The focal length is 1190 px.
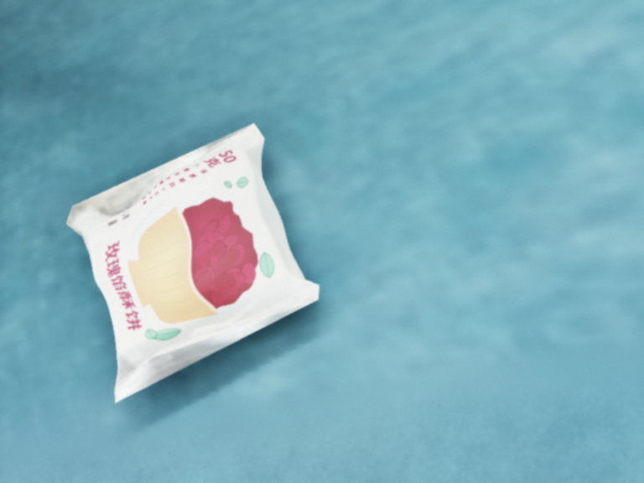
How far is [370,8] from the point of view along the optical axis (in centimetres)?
58.4

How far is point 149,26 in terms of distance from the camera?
2.079ft

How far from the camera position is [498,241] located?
1.620 feet

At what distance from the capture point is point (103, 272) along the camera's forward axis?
20.35 inches

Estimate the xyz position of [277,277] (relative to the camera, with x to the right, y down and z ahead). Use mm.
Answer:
(-19, 15, 497)

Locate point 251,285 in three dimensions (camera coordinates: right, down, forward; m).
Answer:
(-0.030, 0.019, 0.500)

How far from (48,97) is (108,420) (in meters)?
0.201

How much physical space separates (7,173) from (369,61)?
7.83 inches

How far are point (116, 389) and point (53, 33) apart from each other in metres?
0.245

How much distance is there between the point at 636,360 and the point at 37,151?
0.328m

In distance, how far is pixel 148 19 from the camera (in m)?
0.637

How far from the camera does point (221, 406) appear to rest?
50.1 cm

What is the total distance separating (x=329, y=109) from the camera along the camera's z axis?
56.1 cm

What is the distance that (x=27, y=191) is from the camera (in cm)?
60.5

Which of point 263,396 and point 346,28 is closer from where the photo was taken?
point 263,396

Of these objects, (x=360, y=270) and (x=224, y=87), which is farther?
(x=224, y=87)

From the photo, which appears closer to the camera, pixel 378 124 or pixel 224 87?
pixel 378 124
